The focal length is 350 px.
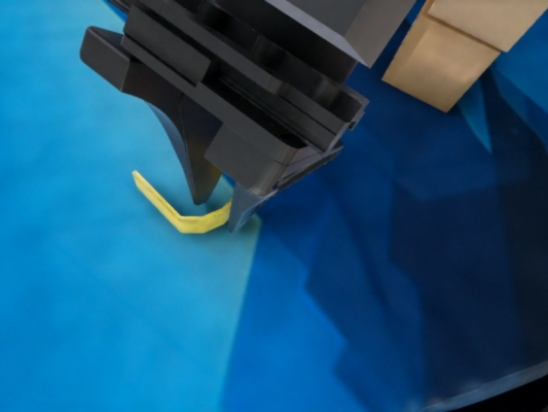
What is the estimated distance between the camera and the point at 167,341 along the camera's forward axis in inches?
7.13

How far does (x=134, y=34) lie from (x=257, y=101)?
4.0cm

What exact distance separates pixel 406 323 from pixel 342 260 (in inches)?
1.99

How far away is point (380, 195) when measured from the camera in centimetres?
24.5

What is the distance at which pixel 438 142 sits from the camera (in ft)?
0.91

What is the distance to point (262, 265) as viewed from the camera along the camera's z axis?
209 mm

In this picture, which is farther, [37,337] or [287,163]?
[37,337]

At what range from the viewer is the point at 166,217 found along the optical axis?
0.21m

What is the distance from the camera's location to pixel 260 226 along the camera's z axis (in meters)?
0.22

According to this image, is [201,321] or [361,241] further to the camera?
[361,241]

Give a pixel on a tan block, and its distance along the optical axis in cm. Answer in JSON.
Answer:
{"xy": [428, 60], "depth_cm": 26.6}

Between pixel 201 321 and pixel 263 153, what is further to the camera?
pixel 201 321

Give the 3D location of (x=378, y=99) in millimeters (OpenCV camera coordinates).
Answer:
(84, -86, 286)

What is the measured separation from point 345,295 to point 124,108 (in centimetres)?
19.2

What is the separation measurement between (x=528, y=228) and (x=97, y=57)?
0.28m

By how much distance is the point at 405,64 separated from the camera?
276mm

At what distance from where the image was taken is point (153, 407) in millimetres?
168

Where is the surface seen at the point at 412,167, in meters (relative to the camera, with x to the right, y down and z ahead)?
(0.102, -0.028, 0.262)
